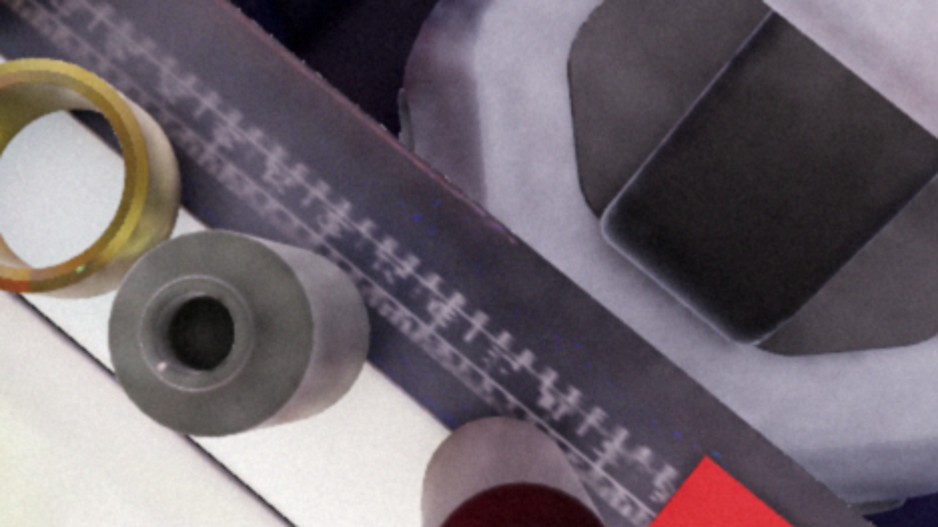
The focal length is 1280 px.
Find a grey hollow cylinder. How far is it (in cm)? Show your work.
Location: (205, 339)
Endpoints: (238, 232), (238, 434)
Apparent size = 434 - 232 = 202 px
Real size ≈ 5.2 cm
Depth = focal length × real size / apparent size = 1280 × 5.2 / 202 = 33.0 cm
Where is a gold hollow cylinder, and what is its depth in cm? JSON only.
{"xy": [41, 89], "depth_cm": 42.8}
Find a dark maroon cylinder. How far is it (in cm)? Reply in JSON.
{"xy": [484, 509], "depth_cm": 29.0}
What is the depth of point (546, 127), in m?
0.86
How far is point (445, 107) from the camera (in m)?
0.89
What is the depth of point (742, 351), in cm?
83.9
